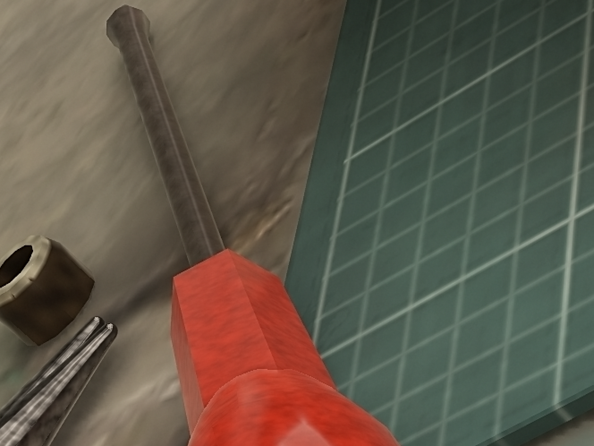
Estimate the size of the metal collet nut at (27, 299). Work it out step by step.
True size ≈ 1.9 cm
Edge pixels: (4, 325), (70, 252)
Size in the image = sqrt((70 - 4)^2 + (325 - 252)^2) = 98 px
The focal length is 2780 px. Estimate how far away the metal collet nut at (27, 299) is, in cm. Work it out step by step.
Depth = focal length * true size / size in the image = 2780 * 1.9 / 98 = 53.9 cm
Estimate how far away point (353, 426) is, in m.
0.369
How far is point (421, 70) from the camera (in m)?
0.483
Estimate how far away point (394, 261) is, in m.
0.442
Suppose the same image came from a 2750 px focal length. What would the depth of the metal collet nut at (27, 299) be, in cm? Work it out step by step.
Depth = focal length * true size / size in the image = 2750 * 1.9 / 98 = 53.3 cm
